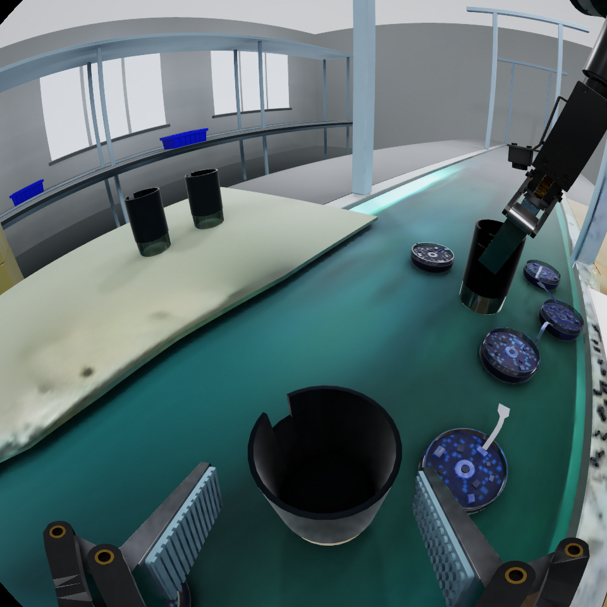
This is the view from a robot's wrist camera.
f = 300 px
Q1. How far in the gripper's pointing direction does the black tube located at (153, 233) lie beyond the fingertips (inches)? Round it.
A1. 11 inches

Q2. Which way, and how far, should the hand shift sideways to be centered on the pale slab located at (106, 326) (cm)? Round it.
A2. 26 centimeters left

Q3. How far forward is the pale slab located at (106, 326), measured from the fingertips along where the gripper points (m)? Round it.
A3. 0.16 meters

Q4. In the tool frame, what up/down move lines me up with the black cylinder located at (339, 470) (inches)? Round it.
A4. 1 inch down

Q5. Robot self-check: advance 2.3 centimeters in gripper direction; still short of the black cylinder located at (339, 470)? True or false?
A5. True

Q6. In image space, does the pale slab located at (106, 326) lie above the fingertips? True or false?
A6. True

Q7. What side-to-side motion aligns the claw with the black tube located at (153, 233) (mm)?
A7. 272 millimeters left

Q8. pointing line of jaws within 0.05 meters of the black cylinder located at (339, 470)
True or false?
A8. True

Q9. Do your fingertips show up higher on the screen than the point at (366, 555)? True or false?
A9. True

